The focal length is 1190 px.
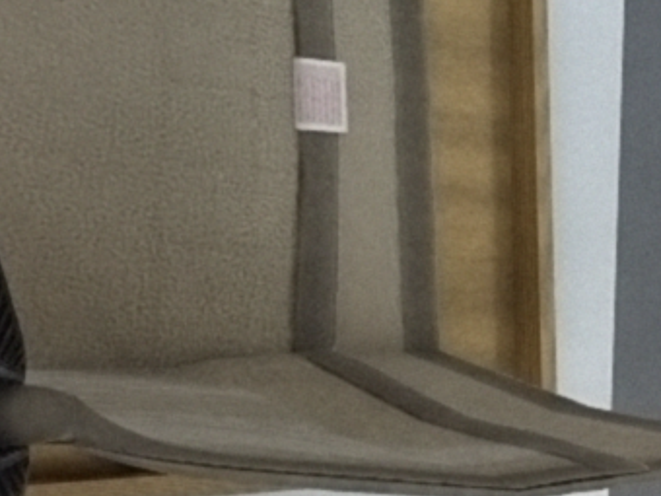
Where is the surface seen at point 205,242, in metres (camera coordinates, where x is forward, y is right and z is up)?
(0.421, -0.042, 0.002)

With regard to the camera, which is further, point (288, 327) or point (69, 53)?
point (288, 327)

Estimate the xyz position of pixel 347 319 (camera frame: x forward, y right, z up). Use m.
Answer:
(0.448, 0.007, -0.027)

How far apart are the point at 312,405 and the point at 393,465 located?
0.10m

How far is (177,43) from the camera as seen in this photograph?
1.391ft

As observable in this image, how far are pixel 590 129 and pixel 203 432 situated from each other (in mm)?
308

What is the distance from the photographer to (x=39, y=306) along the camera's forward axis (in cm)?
39.0

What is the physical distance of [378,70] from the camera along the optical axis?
1.532 feet

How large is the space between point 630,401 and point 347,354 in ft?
4.11

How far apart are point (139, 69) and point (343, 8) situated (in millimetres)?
89

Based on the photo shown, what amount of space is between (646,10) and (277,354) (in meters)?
1.41

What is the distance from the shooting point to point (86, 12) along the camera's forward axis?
40.9 centimetres

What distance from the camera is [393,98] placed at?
1.540 ft

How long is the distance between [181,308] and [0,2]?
0.373 feet

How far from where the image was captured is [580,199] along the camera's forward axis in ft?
1.73

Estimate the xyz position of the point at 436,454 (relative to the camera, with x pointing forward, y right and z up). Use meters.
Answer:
(0.304, 0.027, -0.052)

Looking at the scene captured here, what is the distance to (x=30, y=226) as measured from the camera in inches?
15.41

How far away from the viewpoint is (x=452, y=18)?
491 millimetres

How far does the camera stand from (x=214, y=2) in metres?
0.43
